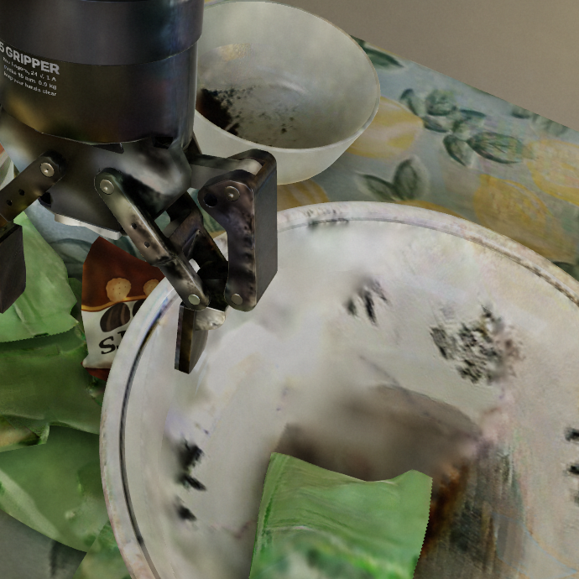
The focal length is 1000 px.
Checking: how far is the spot at (438,343) from the green packet near (303,522)?
=> 174 millimetres.
Please report the distance between the lens and the green packet near (303,522).
=> 507 millimetres.
Tell me the distance between the camera and the spot at (353,452).
=> 582 millimetres.
Give me the range from the camera to the spot at (381,159).
=> 743 millimetres.
Tell me which of the spot at (221,59) and the spot at (438,343) sits nearer to the lens.
=> The spot at (438,343).
If I'm looking through this camera, how far away is the spot at (532,487)?
=> 592 millimetres.
From the camera, how far is the spot at (252,554)?
=> 530 millimetres.
Can you tell how far the spot at (523,480) is from the camera?
=> 594 millimetres.
